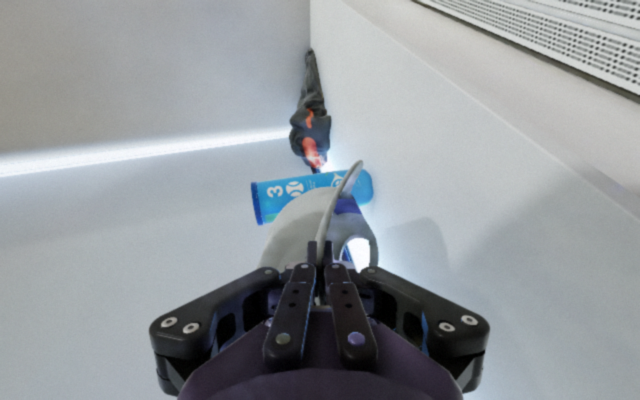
[request] 1000 mm — is the point at (414, 12) closer than that to the camera?
(A) No
(B) Yes
[reply] (B)
[request] What's the depth of the point at (114, 301) in this frame?
(A) 130 mm
(B) 257 mm
(C) 510 mm
[reply] (C)
[request] What distance separates the blue cylinder at (254, 192) from the camera?
(A) 1076 mm
(B) 662 mm
(C) 251 mm
(D) 408 mm
[reply] (D)
[request] What's the spatial distance between the point at (168, 168) and the blue cylinder at (254, 192)?
(A) 568 mm
(B) 317 mm
(C) 1018 mm
[reply] (A)
[request] Let me know the depth of the point at (330, 322).
(A) 413 mm
(B) 201 mm
(C) 97 mm
[reply] (C)
[request] Is the point at (411, 328) at a shallower depth than the point at (614, 170)?
(A) Yes
(B) No
[reply] (A)
[request] How much distance separates the camera from the point at (168, 168)?
(A) 386 mm
(B) 815 mm
[reply] (B)
